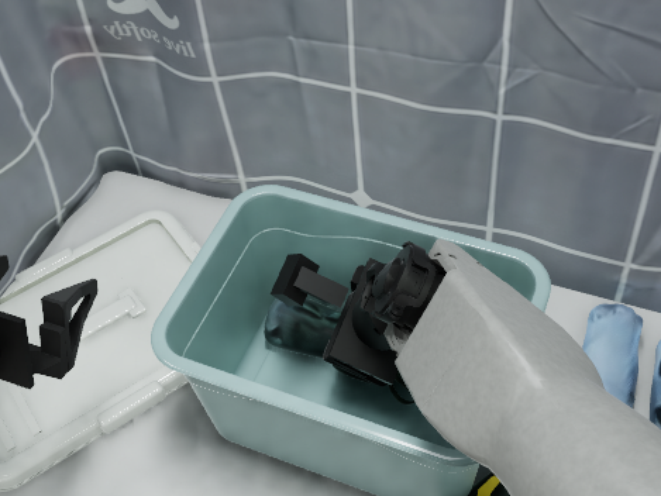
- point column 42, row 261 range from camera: 1014 mm
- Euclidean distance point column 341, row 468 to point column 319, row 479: 54 mm
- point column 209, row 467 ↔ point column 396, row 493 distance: 193 mm
